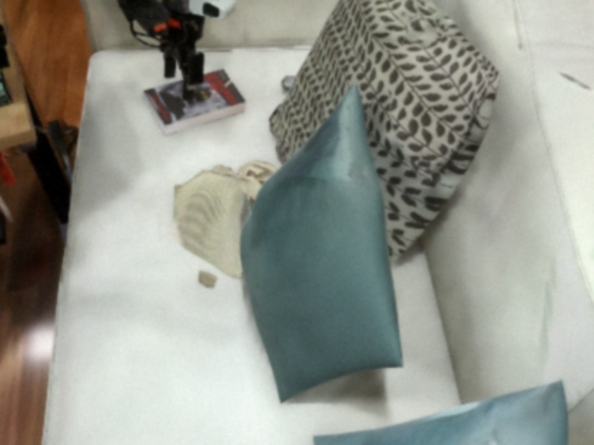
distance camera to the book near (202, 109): 1.50 metres
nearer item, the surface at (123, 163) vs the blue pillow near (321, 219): the blue pillow near (321, 219)
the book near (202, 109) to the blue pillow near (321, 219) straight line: 0.54 metres
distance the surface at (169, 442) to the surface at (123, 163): 0.54 metres
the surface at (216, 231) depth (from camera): 1.34 metres
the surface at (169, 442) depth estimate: 1.17 metres
